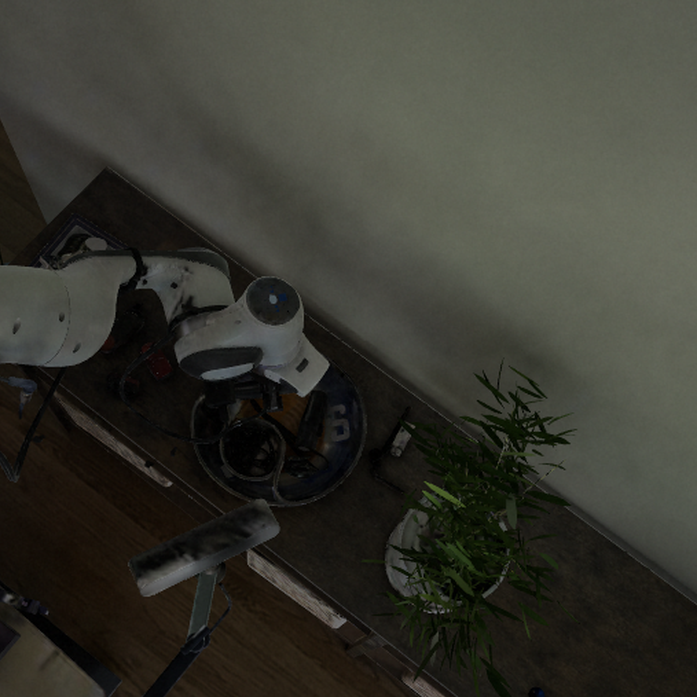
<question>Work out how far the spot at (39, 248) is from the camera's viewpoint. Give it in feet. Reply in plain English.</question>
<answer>The spot at (39, 248) sits about 5.5 feet away.</answer>
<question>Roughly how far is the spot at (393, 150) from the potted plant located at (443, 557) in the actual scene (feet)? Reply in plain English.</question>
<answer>I'd say 1.7 feet.</answer>
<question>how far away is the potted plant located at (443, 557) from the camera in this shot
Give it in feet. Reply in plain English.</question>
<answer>The camera is 4.1 feet from the potted plant located at (443, 557).</answer>
